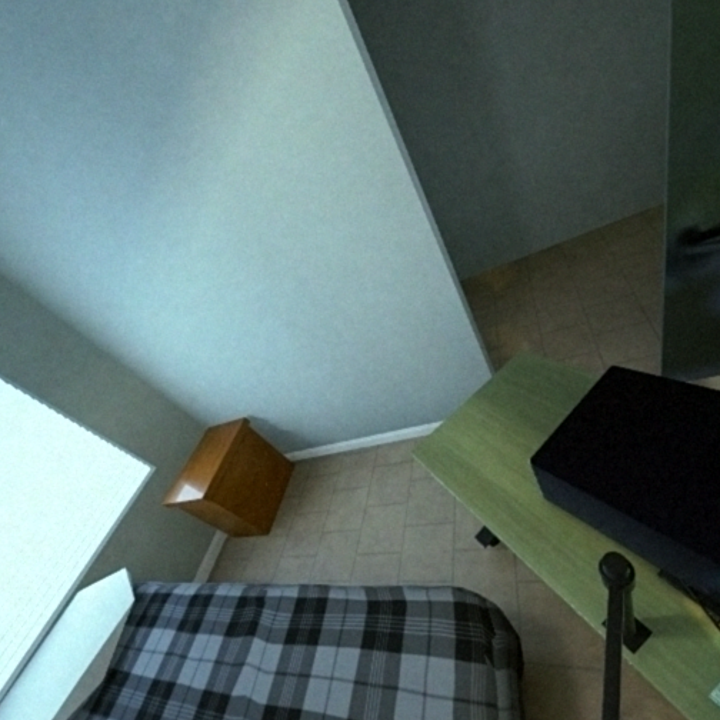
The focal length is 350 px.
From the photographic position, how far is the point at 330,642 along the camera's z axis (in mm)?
1022

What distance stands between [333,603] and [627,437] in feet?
3.45

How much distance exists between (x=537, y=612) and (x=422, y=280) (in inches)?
60.30

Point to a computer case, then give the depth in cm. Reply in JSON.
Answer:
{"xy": [709, 499], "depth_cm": 54.6}

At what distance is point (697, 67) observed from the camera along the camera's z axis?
3.491 ft

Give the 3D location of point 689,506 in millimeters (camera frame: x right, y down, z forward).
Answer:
(623, 280, 554)

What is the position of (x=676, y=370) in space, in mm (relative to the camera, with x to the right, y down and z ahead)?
(1628, 86, 1628)

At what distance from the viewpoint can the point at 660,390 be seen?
29.68 inches

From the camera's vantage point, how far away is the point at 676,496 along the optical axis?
1.892ft

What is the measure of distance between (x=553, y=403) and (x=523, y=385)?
14.4 cm

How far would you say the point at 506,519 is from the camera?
89.6cm

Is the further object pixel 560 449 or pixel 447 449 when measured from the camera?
pixel 447 449

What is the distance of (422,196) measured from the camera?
5.006ft

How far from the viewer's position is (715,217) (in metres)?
1.24

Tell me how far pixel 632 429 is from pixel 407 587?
834mm

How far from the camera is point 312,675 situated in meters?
0.98
